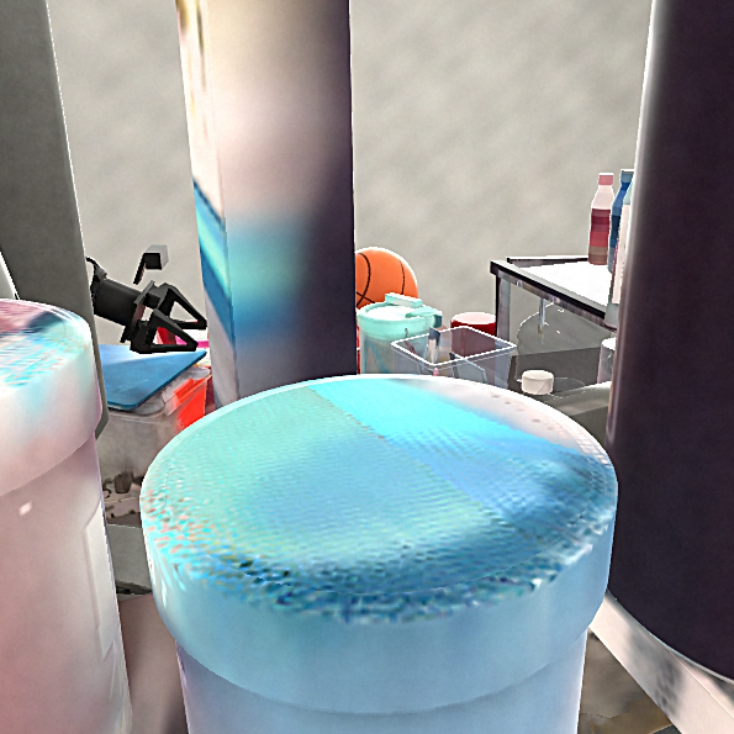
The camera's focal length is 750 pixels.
The spot at pixel (709, 369) vs the blue lidded jar @ (438, 639): how much deeper into the scene is the first?
[a] 2.9 cm
[b] 7.8 cm
[c] 4.8 cm

c

Could you check which is nearer to the camera, the spot at pixel (327, 676) or the spot at pixel (33, 524)?
[a] the spot at pixel (33, 524)
[b] the spot at pixel (327, 676)

b

Is the spot at pixel (164, 589) set back farther from the camera than the spot at pixel (728, 647)?
[a] No
[b] Yes

a

